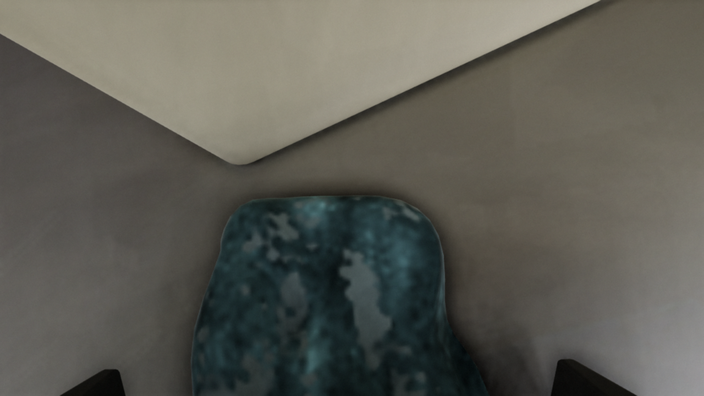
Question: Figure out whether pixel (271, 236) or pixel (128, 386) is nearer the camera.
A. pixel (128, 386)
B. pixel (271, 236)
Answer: B. pixel (271, 236)

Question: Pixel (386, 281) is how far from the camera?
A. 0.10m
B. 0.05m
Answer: A. 0.10m

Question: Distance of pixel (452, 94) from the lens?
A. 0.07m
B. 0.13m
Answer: B. 0.13m

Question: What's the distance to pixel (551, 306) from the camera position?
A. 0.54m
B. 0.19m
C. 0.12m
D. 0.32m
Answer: C. 0.12m

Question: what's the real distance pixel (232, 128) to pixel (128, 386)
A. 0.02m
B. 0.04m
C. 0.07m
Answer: C. 0.07m

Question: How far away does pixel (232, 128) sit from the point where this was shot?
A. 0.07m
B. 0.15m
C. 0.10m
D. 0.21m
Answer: C. 0.10m

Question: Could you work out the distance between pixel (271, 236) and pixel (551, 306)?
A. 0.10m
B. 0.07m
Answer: B. 0.07m

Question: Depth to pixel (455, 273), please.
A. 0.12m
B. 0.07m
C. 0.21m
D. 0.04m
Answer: A. 0.12m

